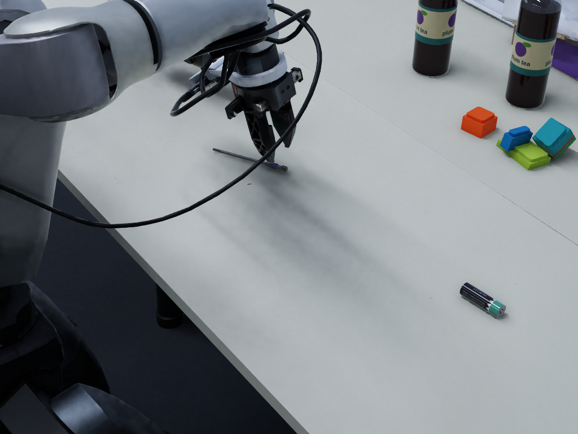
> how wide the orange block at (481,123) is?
0.04 m.
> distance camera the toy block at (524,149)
1.30 m.
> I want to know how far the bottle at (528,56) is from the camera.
1.36 m.
